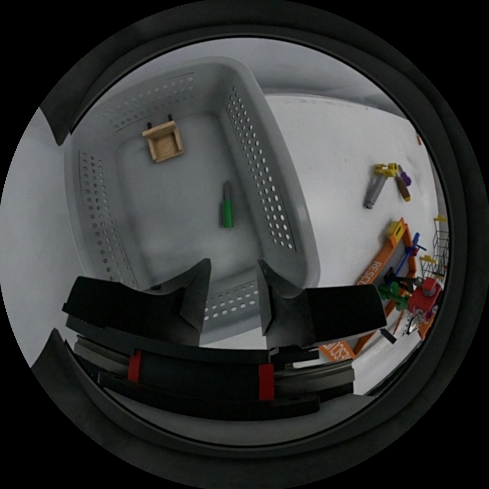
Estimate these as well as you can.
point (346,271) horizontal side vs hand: Right
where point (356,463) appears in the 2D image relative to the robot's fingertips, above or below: Below
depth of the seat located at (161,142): 8.2 inches
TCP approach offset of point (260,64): 12.8 inches
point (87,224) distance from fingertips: 7.1 inches
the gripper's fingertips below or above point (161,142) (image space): Below
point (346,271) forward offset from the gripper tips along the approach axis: 2.8 inches
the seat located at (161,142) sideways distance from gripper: 4.7 inches to the left
